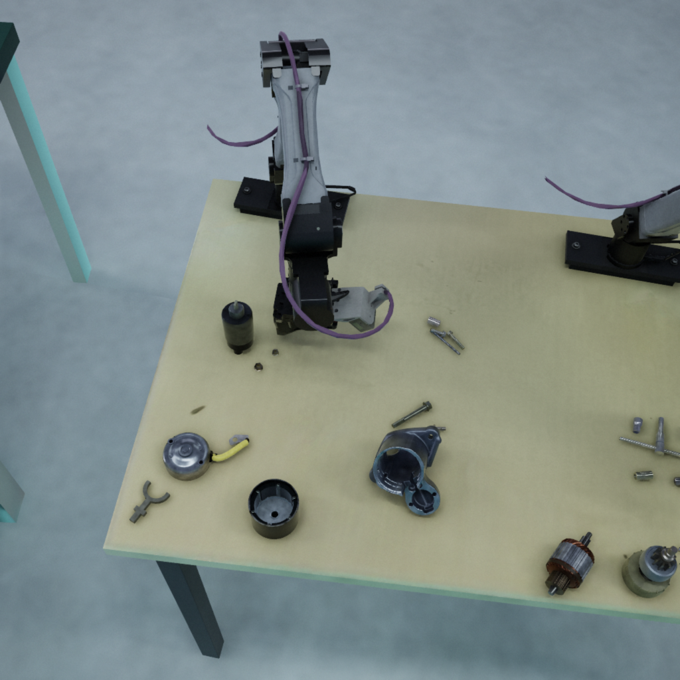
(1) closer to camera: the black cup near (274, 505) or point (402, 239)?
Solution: The black cup near (274, 505), it seems.
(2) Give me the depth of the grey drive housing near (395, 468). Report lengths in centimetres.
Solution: I'd say 114.5 cm.
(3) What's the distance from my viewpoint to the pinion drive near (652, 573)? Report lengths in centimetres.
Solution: Approximately 102.6 cm.
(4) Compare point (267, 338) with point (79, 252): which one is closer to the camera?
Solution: That would be point (267, 338).
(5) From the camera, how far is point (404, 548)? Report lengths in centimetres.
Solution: Looks like 110.1 cm.
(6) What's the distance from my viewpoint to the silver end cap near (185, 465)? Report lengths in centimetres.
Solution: The depth is 113.3 cm.
